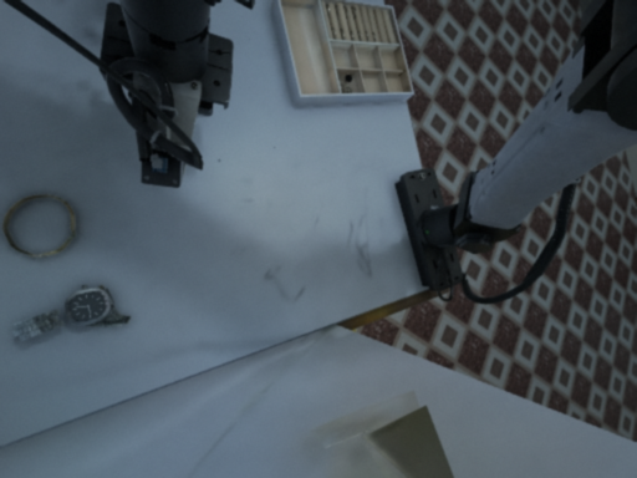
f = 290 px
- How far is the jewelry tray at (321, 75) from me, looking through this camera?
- 0.456 m.
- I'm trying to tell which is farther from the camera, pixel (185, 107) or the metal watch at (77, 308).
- The metal watch at (77, 308).
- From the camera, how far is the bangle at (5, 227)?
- 0.291 m.
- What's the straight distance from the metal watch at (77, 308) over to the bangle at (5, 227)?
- 0.106 m.
